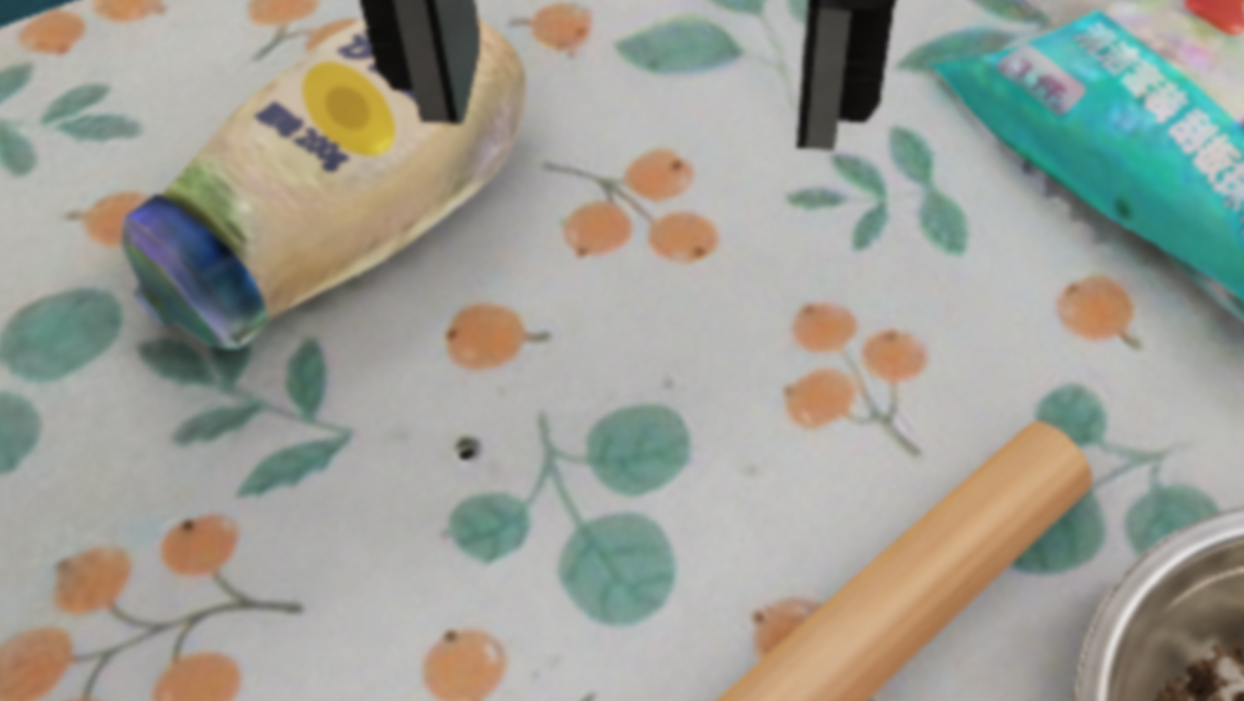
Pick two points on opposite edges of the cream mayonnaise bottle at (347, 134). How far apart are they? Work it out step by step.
True span ≈ 6.9 cm
Edges: (295, 64), (421, 232)
Span in pixels = √((421 − 295)² + (232 − 64)²) = 210 px
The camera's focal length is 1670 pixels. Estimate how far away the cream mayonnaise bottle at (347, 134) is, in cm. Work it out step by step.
Depth = focal length × true span ÷ span in pixels = 1670 × 6.9 ÷ 210 = 54.9 cm
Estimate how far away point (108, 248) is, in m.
0.534
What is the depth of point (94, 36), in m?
0.588
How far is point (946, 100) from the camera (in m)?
0.600
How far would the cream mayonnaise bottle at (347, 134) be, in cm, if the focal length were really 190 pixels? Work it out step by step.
Depth = focal length × true span ÷ span in pixels = 190 × 6.9 ÷ 210 = 6.2 cm
